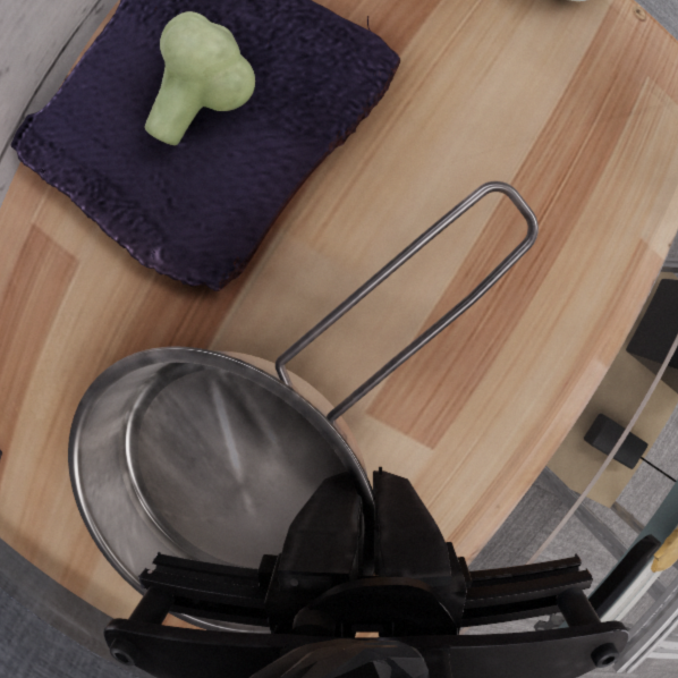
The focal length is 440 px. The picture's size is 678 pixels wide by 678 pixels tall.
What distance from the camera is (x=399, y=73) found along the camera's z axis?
0.444ft

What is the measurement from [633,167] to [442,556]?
6.42 inches

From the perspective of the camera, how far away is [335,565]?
8.0 cm

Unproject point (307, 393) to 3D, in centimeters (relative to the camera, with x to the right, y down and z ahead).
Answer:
(-0.9, 1.6, 12.3)

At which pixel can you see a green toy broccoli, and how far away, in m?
(204, 68), 0.104 m

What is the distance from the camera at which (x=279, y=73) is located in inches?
4.96

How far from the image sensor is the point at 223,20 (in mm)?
121

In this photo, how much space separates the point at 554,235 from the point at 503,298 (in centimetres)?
3.2

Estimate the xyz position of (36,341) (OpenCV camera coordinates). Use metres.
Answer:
(-0.125, 0.005, 0.153)

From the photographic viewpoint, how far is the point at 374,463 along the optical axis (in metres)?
0.163

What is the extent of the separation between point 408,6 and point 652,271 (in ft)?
0.484

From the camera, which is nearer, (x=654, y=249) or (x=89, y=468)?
(x=89, y=468)

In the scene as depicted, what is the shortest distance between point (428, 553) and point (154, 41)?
6.91 inches

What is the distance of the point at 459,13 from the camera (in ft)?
0.427

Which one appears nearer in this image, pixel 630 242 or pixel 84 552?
pixel 630 242

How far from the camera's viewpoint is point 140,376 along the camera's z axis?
5.08 inches

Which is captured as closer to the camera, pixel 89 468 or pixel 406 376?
pixel 89 468

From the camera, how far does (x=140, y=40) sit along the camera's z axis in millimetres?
122

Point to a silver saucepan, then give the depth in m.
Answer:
[243,485], 0.142 m
